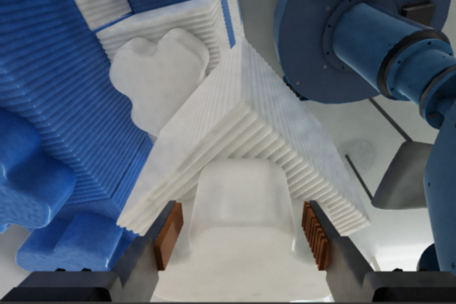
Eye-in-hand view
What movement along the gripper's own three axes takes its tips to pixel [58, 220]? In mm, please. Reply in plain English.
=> To get to pixel [58, 220]: 241 mm left, 102 mm down and 150 mm forward.
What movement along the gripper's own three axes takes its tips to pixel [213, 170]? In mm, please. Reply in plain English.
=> To get to pixel [213, 170]: 18 mm left, 18 mm up and 19 mm forward.
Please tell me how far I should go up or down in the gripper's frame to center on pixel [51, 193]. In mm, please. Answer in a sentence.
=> The TCP, moving up or down in the end effector's frame to center on pixel [51, 193], needs to go 33 mm down.
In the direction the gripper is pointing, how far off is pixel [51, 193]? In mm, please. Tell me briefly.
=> About 91 mm.
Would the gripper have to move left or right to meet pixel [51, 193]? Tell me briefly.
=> My answer: left.
